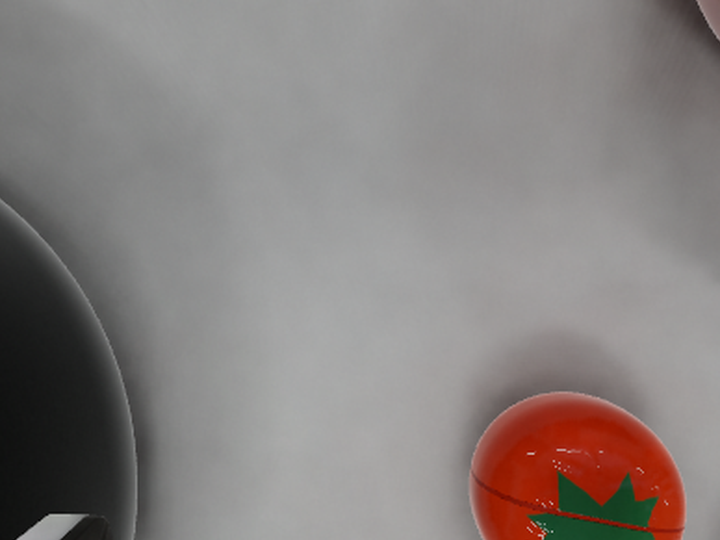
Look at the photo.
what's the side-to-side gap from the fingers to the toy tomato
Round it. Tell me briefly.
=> Just about 6 centimeters right.
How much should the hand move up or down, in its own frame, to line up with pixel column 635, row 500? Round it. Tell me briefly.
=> Move 3 centimeters down.
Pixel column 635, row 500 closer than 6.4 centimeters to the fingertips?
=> No.
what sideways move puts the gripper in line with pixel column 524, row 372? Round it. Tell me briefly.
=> That's 4 centimeters right.
